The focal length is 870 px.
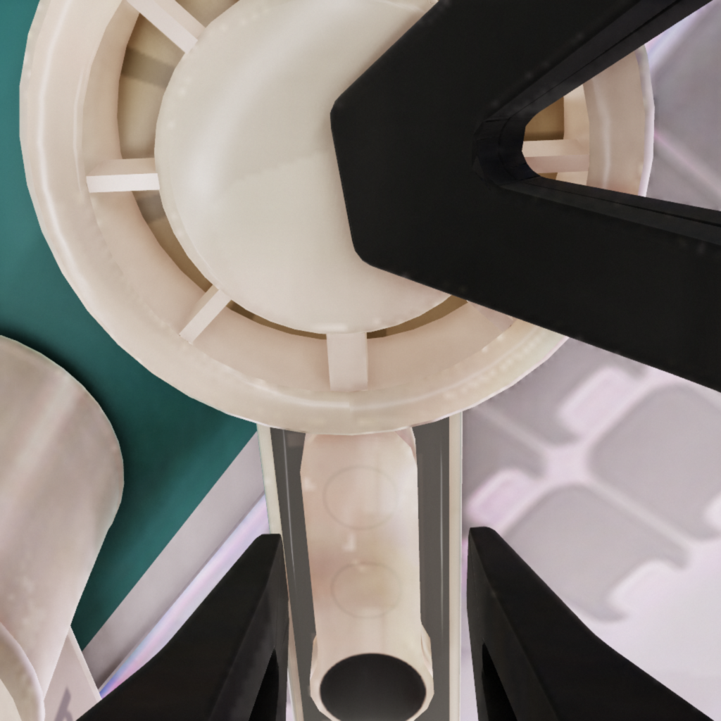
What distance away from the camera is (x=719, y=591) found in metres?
0.175

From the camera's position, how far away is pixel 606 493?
16.4 cm

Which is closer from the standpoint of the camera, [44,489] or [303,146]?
[303,146]

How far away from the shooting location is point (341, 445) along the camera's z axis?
10.6cm

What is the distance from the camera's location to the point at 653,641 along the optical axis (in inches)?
7.16

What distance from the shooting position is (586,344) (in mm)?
150

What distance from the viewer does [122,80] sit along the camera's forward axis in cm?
9.0

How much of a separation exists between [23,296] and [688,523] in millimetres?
130

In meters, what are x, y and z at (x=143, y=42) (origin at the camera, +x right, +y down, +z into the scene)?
(-0.022, -0.032, 0.089)

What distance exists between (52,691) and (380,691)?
67 mm

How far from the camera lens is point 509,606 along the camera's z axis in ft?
0.286

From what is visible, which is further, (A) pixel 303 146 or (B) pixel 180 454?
(B) pixel 180 454

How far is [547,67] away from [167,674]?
59mm

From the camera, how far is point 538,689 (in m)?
0.074

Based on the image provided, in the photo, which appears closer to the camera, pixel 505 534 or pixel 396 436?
pixel 396 436

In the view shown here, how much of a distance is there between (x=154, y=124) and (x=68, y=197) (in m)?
0.015

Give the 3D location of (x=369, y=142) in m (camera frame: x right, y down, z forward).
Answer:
(0.001, -0.018, 0.073)
